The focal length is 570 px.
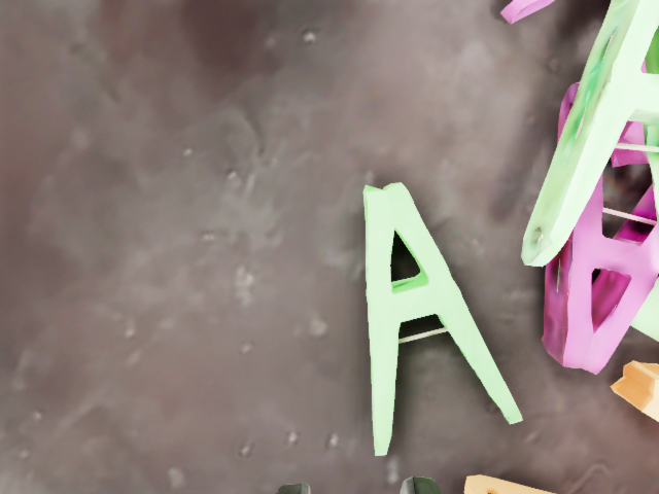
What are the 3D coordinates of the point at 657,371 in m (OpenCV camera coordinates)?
(0.069, 0.026, 0.119)

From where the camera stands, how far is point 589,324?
0.110 metres

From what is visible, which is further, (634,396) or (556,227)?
(634,396)

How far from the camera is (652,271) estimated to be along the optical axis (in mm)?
109

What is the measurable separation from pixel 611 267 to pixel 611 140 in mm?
28

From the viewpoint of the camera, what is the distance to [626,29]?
0.300ft

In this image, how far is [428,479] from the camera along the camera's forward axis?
0.090 metres

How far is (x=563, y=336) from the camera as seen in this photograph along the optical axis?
4.41 inches

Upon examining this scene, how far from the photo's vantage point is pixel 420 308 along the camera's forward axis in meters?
0.111

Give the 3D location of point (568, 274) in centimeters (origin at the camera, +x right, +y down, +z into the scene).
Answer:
(4.6, 0.5, 11.0)

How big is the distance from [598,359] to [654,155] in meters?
0.040

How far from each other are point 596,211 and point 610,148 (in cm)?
1.8

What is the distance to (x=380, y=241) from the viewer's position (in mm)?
109

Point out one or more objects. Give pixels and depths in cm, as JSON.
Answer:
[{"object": "green clip", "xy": [389, 302], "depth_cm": 11.1}]

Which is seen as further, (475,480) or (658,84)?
(475,480)

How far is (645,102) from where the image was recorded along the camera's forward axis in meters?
0.093

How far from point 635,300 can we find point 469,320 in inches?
1.27
